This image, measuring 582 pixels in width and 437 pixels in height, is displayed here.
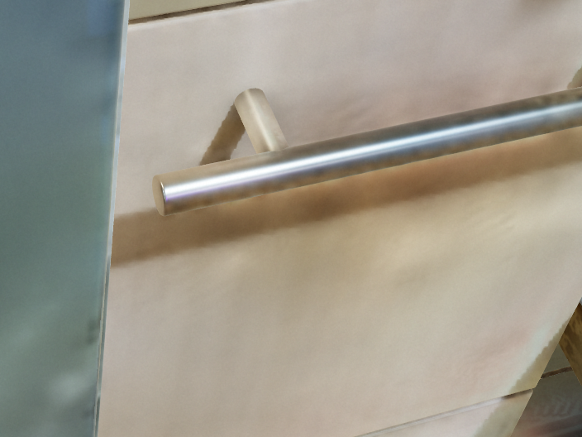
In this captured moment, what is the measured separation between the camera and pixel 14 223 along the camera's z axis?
11.84 inches

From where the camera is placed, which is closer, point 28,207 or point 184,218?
point 28,207

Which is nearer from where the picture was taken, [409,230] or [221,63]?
[221,63]

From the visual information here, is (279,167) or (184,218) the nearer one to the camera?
(279,167)

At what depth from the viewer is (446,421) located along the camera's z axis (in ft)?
2.295

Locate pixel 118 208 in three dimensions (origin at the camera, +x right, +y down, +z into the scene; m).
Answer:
(-0.053, -0.003, 0.477)

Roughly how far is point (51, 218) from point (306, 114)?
0.179 m

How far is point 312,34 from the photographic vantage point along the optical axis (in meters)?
0.443

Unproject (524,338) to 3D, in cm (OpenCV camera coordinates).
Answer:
(10.0, 5.1, 65.9)

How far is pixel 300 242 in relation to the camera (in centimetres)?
53.1

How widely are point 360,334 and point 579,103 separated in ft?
0.553

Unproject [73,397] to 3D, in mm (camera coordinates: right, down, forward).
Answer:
(-51, 42, 364)

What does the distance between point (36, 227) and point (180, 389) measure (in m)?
0.288

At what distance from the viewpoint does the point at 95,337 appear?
0.346m

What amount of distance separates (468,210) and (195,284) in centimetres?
10.3

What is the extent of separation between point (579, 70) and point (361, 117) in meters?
0.079

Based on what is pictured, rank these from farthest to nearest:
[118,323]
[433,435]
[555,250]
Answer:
[433,435] → [555,250] → [118,323]

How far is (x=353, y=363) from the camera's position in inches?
24.39

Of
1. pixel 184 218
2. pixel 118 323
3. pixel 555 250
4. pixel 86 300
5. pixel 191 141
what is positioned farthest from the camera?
pixel 555 250

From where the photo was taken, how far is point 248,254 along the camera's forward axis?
525 mm

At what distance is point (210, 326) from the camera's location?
55.5cm

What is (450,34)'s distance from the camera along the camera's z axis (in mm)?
466

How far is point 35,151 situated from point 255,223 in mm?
229
